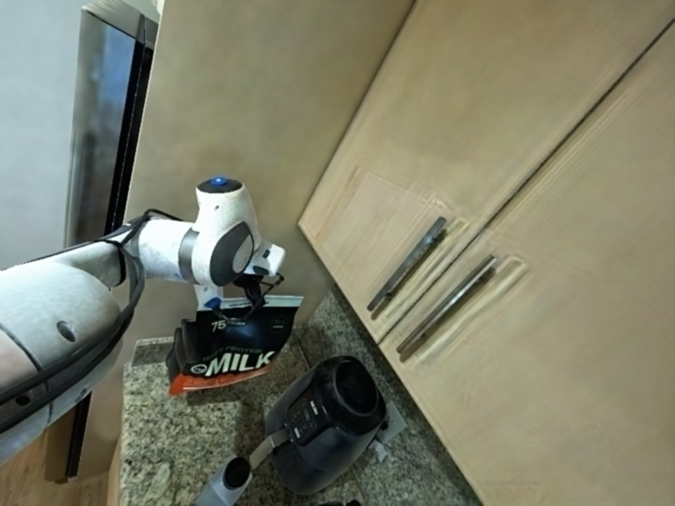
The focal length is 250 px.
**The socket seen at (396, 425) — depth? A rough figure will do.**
30 inches

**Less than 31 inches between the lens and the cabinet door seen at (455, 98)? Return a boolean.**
true

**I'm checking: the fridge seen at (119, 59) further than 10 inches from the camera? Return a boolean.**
true

